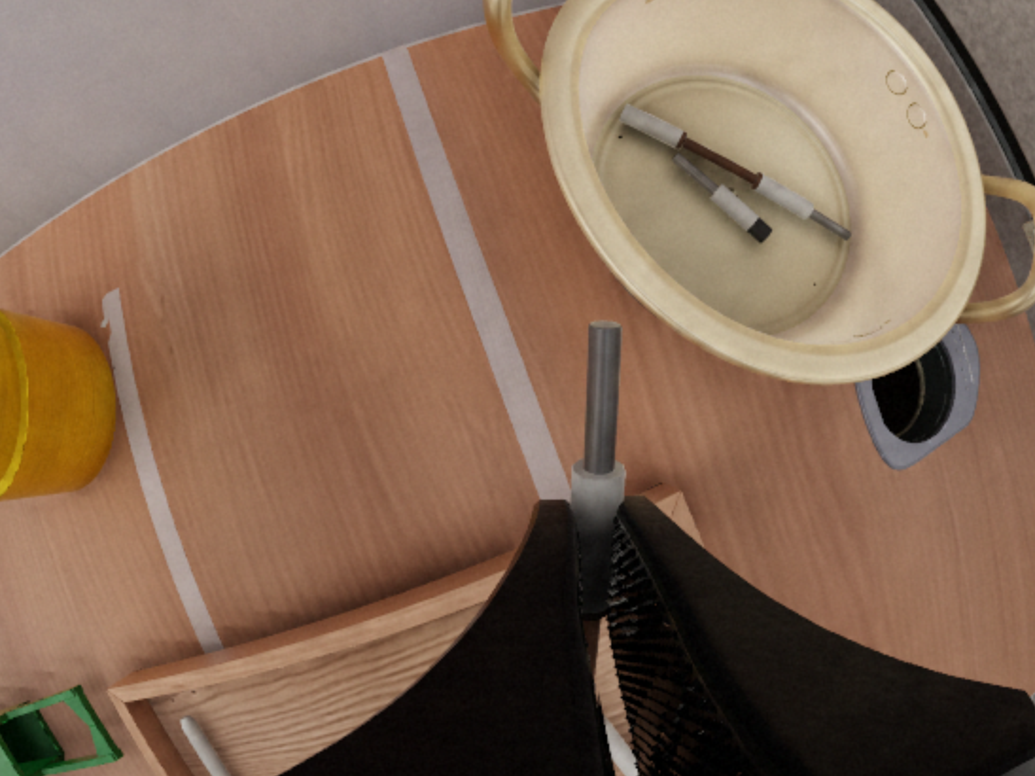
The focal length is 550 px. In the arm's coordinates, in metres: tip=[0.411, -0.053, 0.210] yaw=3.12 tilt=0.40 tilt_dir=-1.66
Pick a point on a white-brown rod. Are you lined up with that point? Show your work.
White-brown rod: pixel (806, 209)
Spot straight below the gripper: (548, 469)
Gap right in the picture ~ 0.109 m
Gap up in the picture ~ 0.103 m
Picture right, in the arm's axes = (cos(yaw), sin(yaw)) = (cos(3.12), sin(3.12)) = (-1.000, 0.022)
Picture up, in the arm's axes = (-sin(yaw), cos(yaw)) = (-0.022, -1.000)
Move = gap right * picture right + gap up * picture up = 0.109 * (-1.000, 0.022) + 0.103 * (-0.022, -1.000) = (-0.111, -0.101) m
Target = tip + move = (0.411, -0.053) + (-0.111, -0.101) = (0.300, -0.154) m
Distance to move = sqrt((-0.111)**2 + (-0.101)**2) = 0.150 m
Lined up (within 0.02 m)? 0.150 >= 0.02, so no
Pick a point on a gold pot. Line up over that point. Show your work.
Gold pot: pixel (793, 309)
Spot straight below the gripper: (548, 469)
Gap right in the picture ~ 0.102 m
Gap up in the picture ~ 0.062 m
Picture right, in the arm's axes = (cos(yaw), sin(yaw)) = (cos(3.12), sin(3.12)) = (-1.000, 0.022)
Picture up, in the arm's axes = (-sin(yaw), cos(yaw)) = (-0.022, -1.000)
Move = gap right * picture right + gap up * picture up = 0.102 * (-1.000, 0.022) + 0.062 * (-0.022, -1.000) = (-0.103, -0.060) m
Target = tip + move = (0.411, -0.053) + (-0.103, -0.060) = (0.308, -0.113) m
Distance to move = sqrt((-0.103)**2 + (-0.060)**2) = 0.119 m
Lined up already (within 0.02 m)? 0.119 >= 0.02, so no
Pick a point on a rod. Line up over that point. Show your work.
Rod: pixel (210, 754)
Spot straight below the gripper: (548, 469)
Gap right in the picture ~ -0.146 m
Gap up in the picture ~ -0.133 m
Picture right, in the arm's axes = (cos(yaw), sin(yaw)) = (cos(3.12), sin(3.12)) = (-1.000, 0.022)
Picture up, in the arm's axes = (-sin(yaw), cos(yaw)) = (-0.022, -1.000)
Move = gap right * picture right + gap up * picture up = -0.146 * (-1.000, 0.022) + (-0.133) * (-0.022, -1.000) = (0.149, 0.130) m
Target = tip + move = (0.411, -0.053) + (0.149, 0.130) = (0.560, 0.077) m
Distance to move = sqrt(0.149**2 + 0.130**2) = 0.198 m
Lined up already (within 0.02 m)? 0.198 >= 0.02, so no
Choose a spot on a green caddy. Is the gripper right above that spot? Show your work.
Green caddy: pixel (44, 748)
Spot straight below the gripper: (548, 469)
Gap right in the picture ~ -0.284 m
Gap up in the picture ~ -0.184 m
Picture right, in the arm's axes = (cos(yaw), sin(yaw)) = (cos(3.12), sin(3.12)) = (-1.000, 0.022)
Picture up, in the arm's axes = (-sin(yaw), cos(yaw)) = (-0.022, -1.000)
Move = gap right * picture right + gap up * picture up = -0.284 * (-1.000, 0.022) + (-0.184) * (-0.022, -1.000) = (0.288, 0.178) m
Target = tip + move = (0.411, -0.053) + (0.288, 0.178) = (0.699, 0.125) m
Distance to move = sqrt(0.288**2 + 0.178**2) = 0.339 m
Lined up (within 0.02 m)? 0.339 >= 0.02, so no
